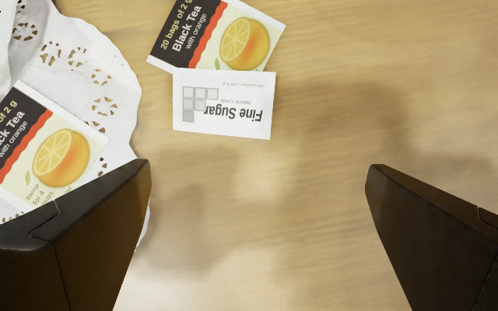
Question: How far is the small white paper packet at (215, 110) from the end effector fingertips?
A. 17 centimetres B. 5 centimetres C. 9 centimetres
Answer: C.

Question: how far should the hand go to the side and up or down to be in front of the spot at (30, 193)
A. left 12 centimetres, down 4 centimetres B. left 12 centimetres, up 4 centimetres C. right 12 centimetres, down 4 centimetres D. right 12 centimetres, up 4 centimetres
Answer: A.

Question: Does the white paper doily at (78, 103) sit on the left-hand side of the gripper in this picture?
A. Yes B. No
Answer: A.

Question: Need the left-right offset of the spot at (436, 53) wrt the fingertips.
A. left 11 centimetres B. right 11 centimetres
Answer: B.

